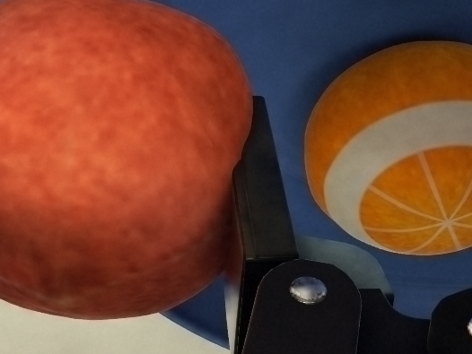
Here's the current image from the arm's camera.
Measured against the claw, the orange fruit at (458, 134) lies right.
